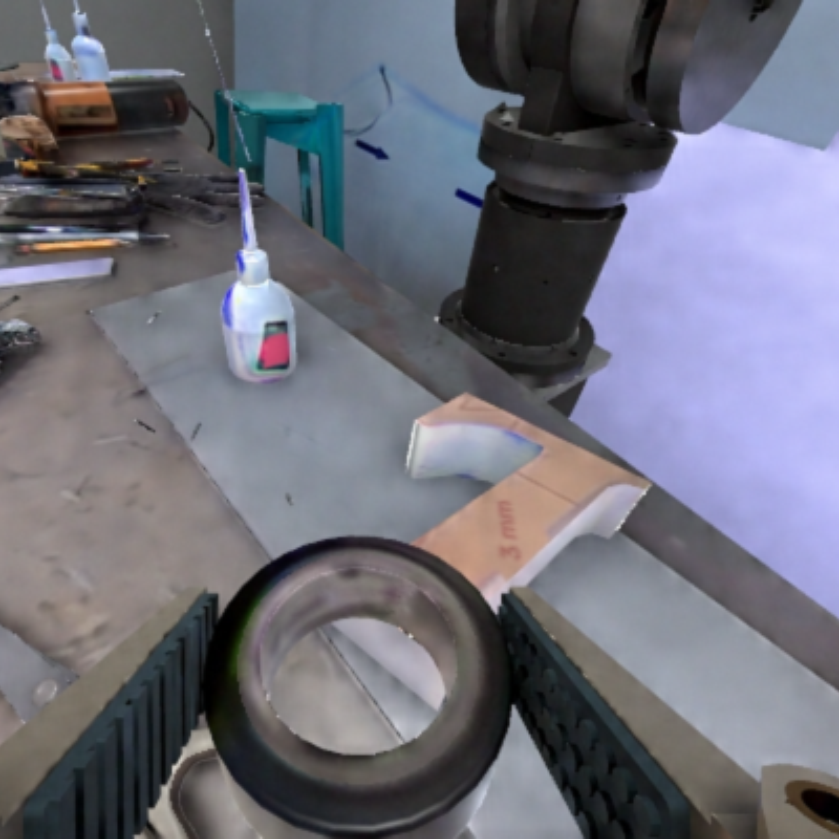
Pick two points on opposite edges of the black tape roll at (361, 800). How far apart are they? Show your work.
Actual size: about 5.6 cm
Opposite edges: (201, 686), (513, 686)
Apparent size = 513 - 201 = 312 px
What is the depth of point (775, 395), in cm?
71.2
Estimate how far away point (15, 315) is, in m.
0.342
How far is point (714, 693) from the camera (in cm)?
17.5
